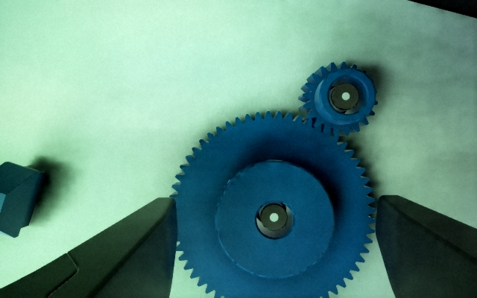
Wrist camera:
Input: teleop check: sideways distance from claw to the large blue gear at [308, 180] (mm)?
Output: The left/right displacement of the large blue gear at [308, 180] relative to the tool tip is 10 mm to the right.
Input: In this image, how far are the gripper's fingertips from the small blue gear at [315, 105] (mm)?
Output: The gap from the gripper tips to the small blue gear at [315, 105] is around 42 mm.
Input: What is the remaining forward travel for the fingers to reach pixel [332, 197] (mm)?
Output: Depth-wise, along the approach, pixel [332, 197] lies in front of the fingers by 28 mm.
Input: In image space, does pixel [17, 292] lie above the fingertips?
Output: No.
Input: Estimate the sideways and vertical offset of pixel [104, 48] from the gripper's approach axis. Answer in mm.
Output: Aligning the claw with pixel [104, 48] in the gripper's frame takes 52 mm to the left and 32 mm up.
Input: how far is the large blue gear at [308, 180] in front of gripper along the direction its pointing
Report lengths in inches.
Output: The fingertips would draw even with the large blue gear at [308, 180] after a forward move of 0.8 in.
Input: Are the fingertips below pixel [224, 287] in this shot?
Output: No.
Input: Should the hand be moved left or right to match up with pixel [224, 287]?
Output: Measured against the claw, pixel [224, 287] lies left.
